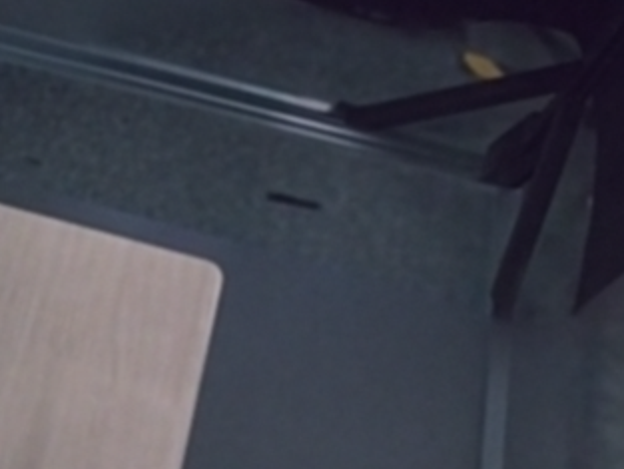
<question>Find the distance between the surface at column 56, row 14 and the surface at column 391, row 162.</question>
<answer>Somewhere around 0.70 meters.</answer>
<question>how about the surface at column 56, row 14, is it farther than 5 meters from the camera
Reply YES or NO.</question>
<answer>NO</answer>
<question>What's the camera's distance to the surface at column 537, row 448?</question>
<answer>About 2.78 meters from the camera.</answer>
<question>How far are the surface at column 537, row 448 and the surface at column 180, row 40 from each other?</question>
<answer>Roughly 1.03 meters in a straight line.</answer>
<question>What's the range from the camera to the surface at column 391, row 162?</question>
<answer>It's 2.97 meters away.</answer>
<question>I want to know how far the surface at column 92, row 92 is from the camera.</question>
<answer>Maybe 2.86 meters.</answer>
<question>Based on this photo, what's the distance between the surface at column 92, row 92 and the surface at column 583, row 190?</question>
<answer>I'd say 0.99 meters.</answer>
